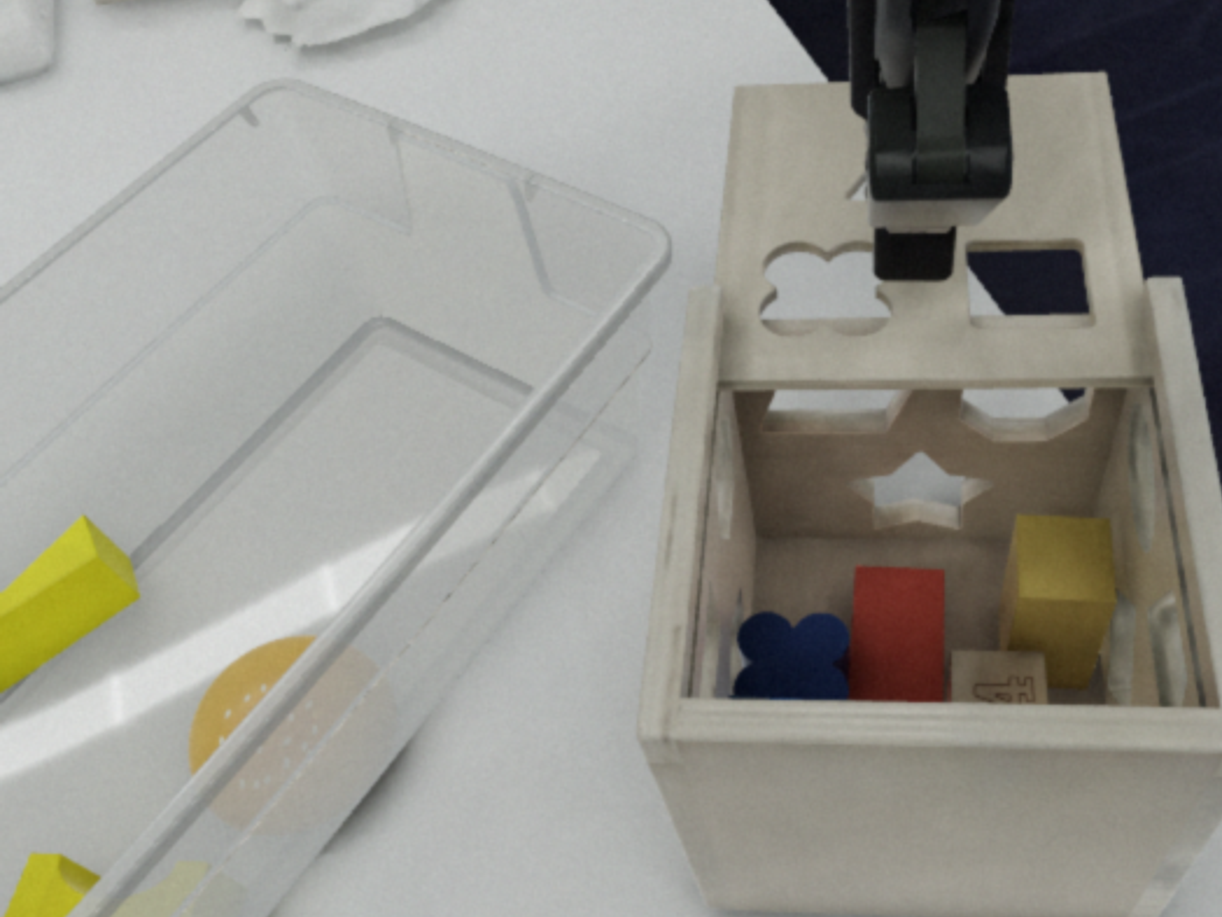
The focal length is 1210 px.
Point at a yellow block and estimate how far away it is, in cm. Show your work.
Pixel: (31, 607)
Endpoints: (26, 569), (76, 641)
Size in the image = √((76 − 26)² + (641 − 569)²) = 88 px
True size ≈ 3.4 cm
Distance from the camera = focal length × true size ÷ size in the image = 1210 × 3.4 ÷ 88 = 46.8 cm
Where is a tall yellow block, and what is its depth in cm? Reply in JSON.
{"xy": [1076, 603], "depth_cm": 36.0}
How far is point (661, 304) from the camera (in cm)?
54.4
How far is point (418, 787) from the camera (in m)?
0.42
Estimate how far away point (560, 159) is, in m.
0.61
